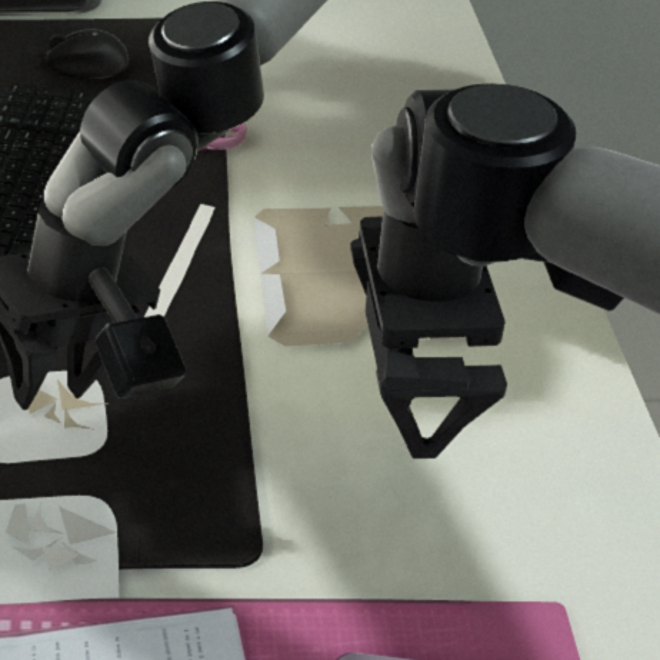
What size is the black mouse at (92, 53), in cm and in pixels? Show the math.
Real span ≈ 8.1 cm
Endpoints: (47, 53), (127, 53)
Span in pixels = 127 - 47 = 80 px
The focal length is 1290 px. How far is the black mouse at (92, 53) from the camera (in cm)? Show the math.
Distance = focal length × real span / span in pixels = 1290 × 8.1 / 80 = 130.6 cm
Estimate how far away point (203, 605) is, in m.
0.79
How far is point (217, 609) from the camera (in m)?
0.79
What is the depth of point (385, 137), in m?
0.62
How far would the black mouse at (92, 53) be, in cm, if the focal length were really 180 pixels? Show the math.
Distance = focal length × real span / span in pixels = 180 × 8.1 / 80 = 18.2 cm
